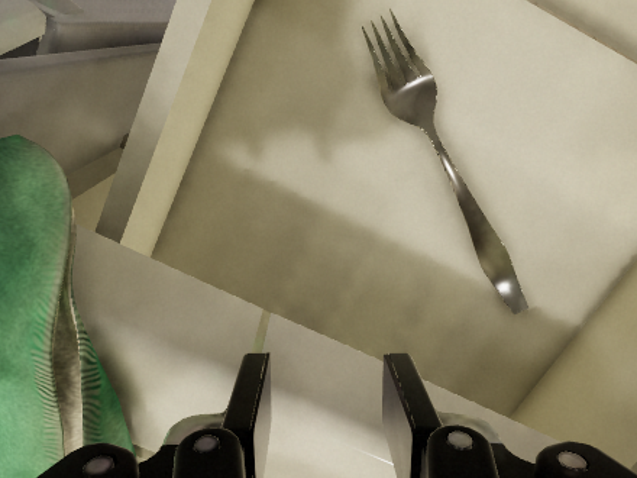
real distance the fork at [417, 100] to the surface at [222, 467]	25 cm
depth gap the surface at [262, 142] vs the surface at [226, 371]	15 cm
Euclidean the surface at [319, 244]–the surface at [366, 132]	8 cm
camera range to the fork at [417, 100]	30 cm
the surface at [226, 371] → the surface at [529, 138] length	23 cm
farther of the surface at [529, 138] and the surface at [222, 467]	the surface at [529, 138]
